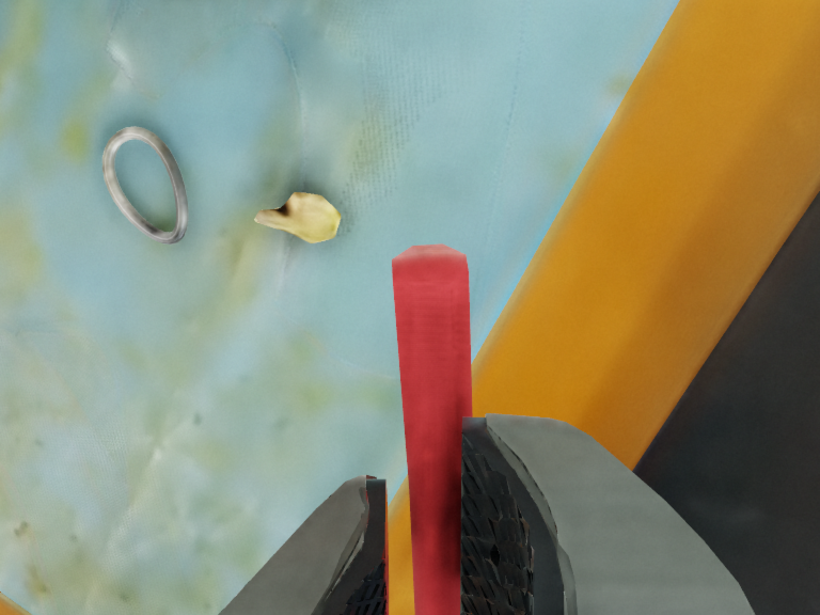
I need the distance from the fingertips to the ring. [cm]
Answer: roughly 14.2cm
